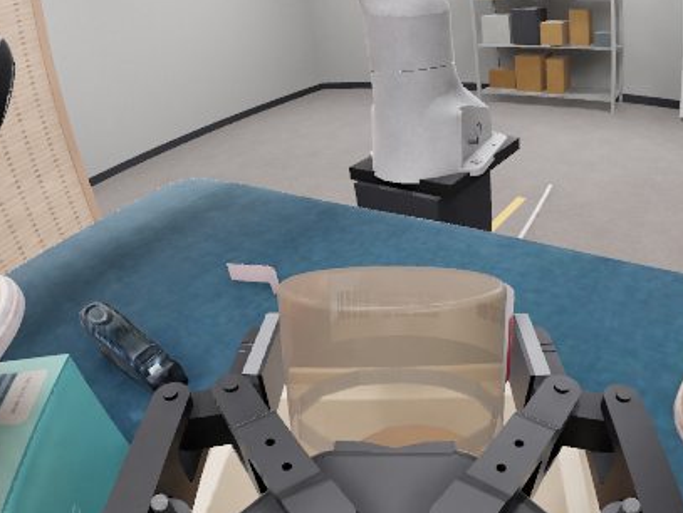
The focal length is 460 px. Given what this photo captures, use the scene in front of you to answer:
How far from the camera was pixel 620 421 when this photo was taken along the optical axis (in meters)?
0.10

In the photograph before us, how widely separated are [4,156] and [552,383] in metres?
1.16

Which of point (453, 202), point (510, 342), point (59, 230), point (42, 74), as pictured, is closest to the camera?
point (510, 342)

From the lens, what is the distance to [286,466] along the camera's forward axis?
10.0 centimetres

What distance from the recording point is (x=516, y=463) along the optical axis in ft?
0.30

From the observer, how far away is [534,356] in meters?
0.13

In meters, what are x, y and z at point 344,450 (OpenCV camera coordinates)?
(0.000, 0.049, 0.110)

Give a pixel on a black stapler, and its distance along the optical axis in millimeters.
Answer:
(151, 371), 321 millimeters

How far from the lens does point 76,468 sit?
0.21 metres

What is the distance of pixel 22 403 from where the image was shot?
0.20m

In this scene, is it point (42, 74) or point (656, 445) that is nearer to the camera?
point (656, 445)

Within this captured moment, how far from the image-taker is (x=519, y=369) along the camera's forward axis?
0.459ft

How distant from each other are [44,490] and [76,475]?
31mm

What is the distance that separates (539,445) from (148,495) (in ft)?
0.31

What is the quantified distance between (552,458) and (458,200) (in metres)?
0.49

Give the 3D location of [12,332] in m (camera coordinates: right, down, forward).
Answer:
(-0.135, 0.032, 0.152)

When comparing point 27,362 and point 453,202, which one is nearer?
point 27,362

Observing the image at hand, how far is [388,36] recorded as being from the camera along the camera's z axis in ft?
1.60
